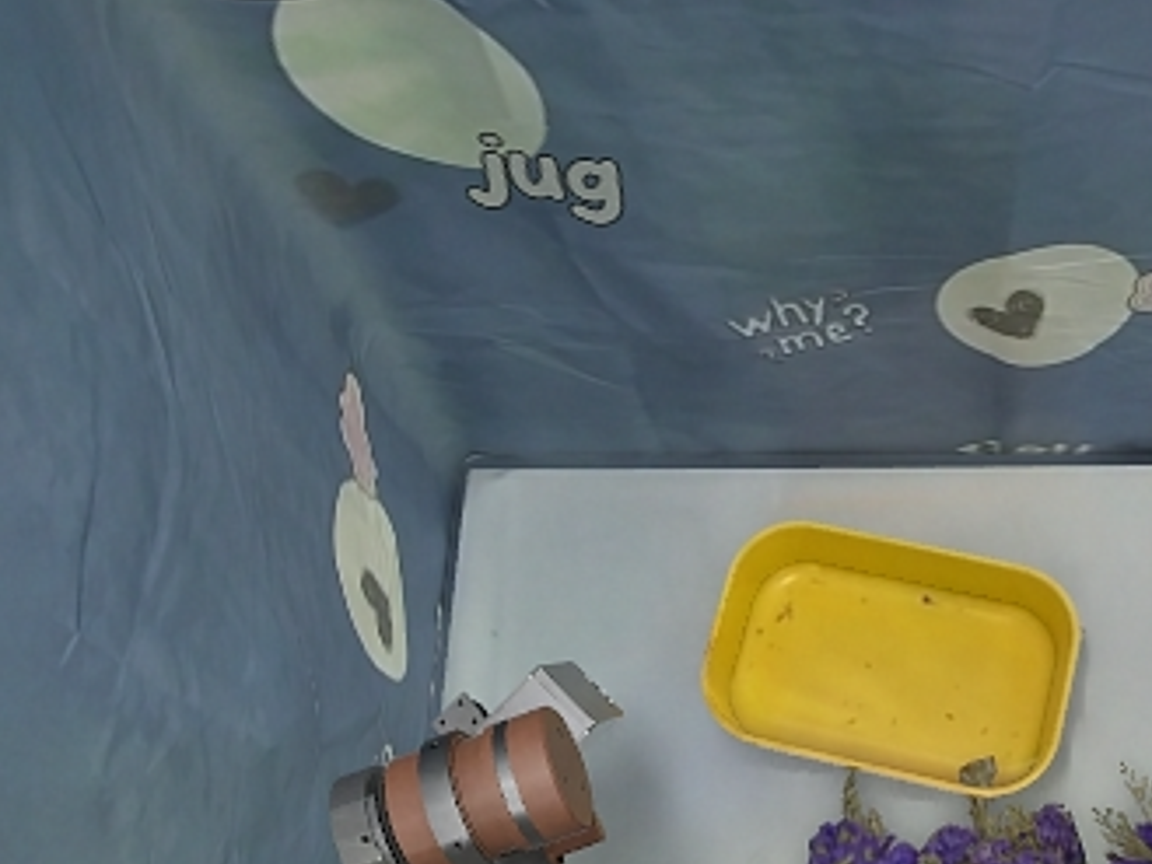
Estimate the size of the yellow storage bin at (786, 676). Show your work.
Physical span: about 24.6 cm
Edges: (714, 617), (1067, 696)
Span in the image = sqrt((1067 - 714)^2 + (696 - 617)^2) = 362 px
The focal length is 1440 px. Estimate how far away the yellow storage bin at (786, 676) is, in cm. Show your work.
Depth = focal length * physical span / span in the image = 1440 * 24.6 / 362 = 97.9 cm
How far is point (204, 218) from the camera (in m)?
0.719
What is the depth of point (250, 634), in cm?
66.6
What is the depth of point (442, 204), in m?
0.825
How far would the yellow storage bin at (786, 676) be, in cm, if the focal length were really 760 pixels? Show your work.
Depth = focal length * physical span / span in the image = 760 * 24.6 / 362 = 51.6 cm
